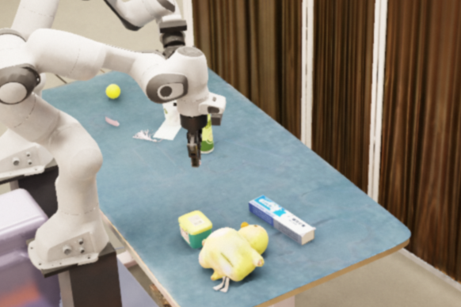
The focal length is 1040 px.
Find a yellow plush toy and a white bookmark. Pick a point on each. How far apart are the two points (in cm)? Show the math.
Yellow plush toy: at (230, 257), depth ≈ 278.5 cm
White bookmark: at (167, 131), depth ≈ 348.0 cm
Offset across the image ≈ 39.2 cm
Depth offset = 348.0 − 278.5 = 69.5 cm
Straight-line distance = √(offset across the image² + depth offset²) = √(39.2² + 69.5²) = 79.8 cm
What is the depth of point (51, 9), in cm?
310.0
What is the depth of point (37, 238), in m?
2.882
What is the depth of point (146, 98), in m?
3.677
